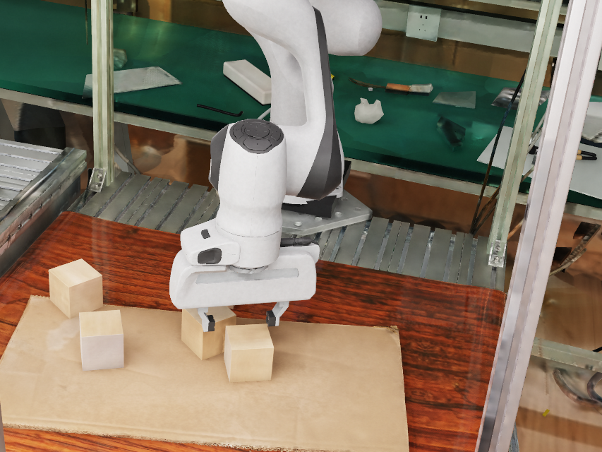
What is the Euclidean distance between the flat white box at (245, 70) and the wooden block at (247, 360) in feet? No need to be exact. 4
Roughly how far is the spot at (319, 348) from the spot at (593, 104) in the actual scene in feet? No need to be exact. 4
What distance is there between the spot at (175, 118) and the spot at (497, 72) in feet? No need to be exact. 3
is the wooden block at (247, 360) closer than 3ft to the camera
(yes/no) No.
